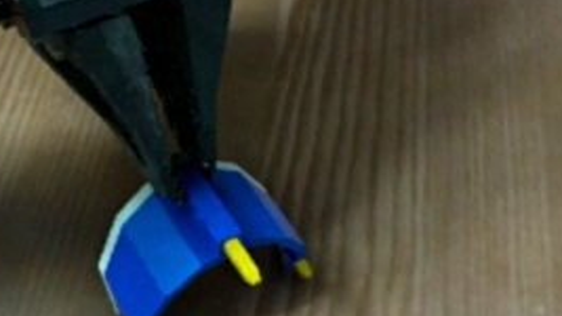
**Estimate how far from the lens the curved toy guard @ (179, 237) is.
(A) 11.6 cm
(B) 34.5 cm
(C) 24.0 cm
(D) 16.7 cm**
B

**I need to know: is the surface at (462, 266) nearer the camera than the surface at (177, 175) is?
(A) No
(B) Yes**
A

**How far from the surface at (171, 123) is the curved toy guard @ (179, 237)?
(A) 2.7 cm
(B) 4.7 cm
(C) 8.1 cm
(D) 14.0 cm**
B

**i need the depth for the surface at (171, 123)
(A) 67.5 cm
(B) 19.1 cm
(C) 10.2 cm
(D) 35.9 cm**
D

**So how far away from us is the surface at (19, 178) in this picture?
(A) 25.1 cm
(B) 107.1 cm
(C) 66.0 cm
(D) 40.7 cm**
D

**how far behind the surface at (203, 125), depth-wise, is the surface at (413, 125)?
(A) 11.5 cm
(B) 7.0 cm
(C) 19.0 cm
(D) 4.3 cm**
A

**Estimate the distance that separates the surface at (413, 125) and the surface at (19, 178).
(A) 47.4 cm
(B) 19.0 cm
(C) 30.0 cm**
B

